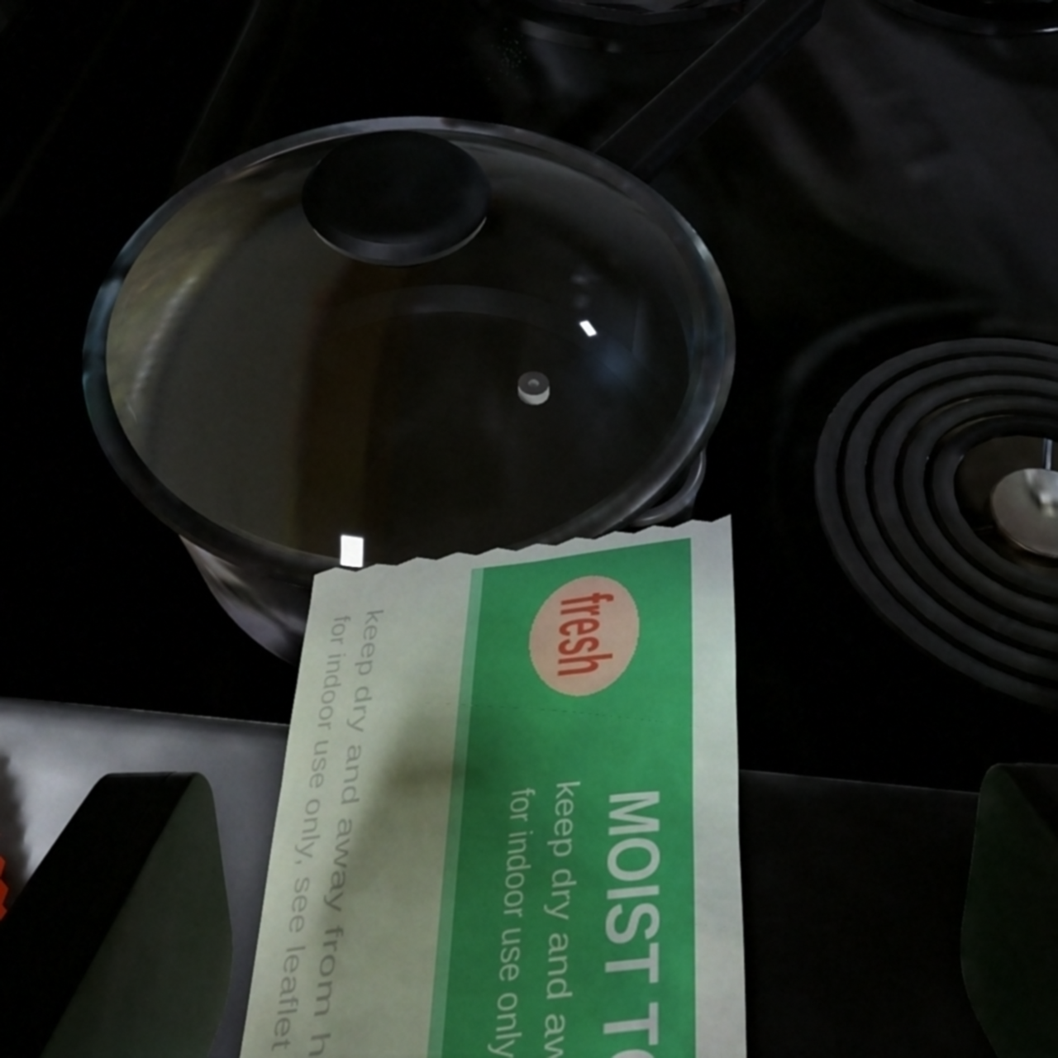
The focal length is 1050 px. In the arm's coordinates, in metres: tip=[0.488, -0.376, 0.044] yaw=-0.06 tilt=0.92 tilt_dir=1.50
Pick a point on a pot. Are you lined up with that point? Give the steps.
Pot: at (738, 46)
Going straight down, the gripper lands at: (577, 891)
Offset right in the image ~ 0.082 m
Offset up in the image ~ 0.381 m
Image right, in the arm's axes = (cos(yaw), sin(yaw)) = (cos(-0.06), sin(-0.06)) = (0.998, -0.060)
Image up, in the arm's axes = (-sin(yaw), cos(yaw)) = (0.060, 0.998)
Move = offset right * image right + offset up * image up = 0.082 * (0.998, -0.060) + 0.381 * (0.060, 0.998) = (0.105, 0.375) m
New position = tip + move = (0.488, -0.376) + (0.105, 0.375) = (0.593, -0.001) m
Distance to move = sqrt(0.105**2 + 0.375**2) = 0.389 m
Lined up (within 0.02 m)? 0.389 >= 0.02, so no
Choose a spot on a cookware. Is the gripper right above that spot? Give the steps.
Cookware: at (306, 328)
Going straight down, the gripper lands at: (577, 891)
Offset right in the image ~ -0.066 m
Offset up in the image ~ 0.183 m
Image right, in the arm's axes = (cos(yaw), sin(yaw)) = (cos(-0.06), sin(-0.06)) = (0.998, -0.060)
Image up, in the arm's axes = (-sin(yaw), cos(yaw)) = (0.060, 0.998)
Move = offset right * image right + offset up * image up = -0.066 * (0.998, -0.060) + 0.183 * (0.060, 0.998) = (-0.055, 0.187) m
New position = tip + move = (0.488, -0.376) + (-0.055, 0.187) = (0.433, -0.189) m
Distance to move = sqrt((-0.055)**2 + 0.187**2) = 0.195 m
Lined up (within 0.02 m)? 0.195 >= 0.02, so no
